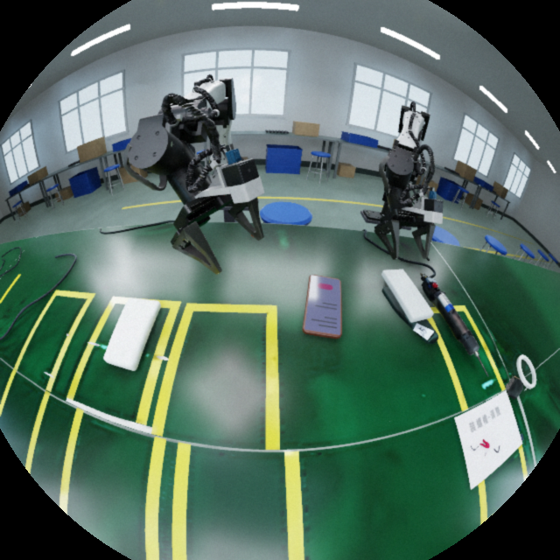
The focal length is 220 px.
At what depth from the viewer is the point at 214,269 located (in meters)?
0.290

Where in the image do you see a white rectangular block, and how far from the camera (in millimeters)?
[134,321], 345 millimeters

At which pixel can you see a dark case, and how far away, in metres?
[430,338], 0.370 metres

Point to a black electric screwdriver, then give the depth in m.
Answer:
(461, 335), 0.343 m

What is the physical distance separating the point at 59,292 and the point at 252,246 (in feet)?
1.930

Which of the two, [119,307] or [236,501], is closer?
[236,501]

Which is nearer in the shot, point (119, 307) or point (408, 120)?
point (119, 307)

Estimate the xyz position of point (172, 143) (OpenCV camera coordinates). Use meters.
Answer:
(-0.125, -0.158, 0.198)

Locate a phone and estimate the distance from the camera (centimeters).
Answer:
[329, 302], 43.1 centimeters

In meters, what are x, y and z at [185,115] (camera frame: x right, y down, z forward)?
(-0.136, -0.239, 0.232)

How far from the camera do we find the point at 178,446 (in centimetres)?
22.1

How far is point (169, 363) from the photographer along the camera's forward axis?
316mm

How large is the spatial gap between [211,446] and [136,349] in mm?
203

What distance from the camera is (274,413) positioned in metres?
0.277

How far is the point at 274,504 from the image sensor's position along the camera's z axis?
6.91 inches

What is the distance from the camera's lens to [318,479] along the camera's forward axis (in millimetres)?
204

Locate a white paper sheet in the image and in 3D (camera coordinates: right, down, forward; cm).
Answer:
(471, 430), at (35.3, 27.7, 22.1)

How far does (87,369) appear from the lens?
0.271 m

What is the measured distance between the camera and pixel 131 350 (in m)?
0.302

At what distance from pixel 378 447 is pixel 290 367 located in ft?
0.643

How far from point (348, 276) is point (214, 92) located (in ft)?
1.691

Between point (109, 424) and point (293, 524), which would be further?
point (109, 424)
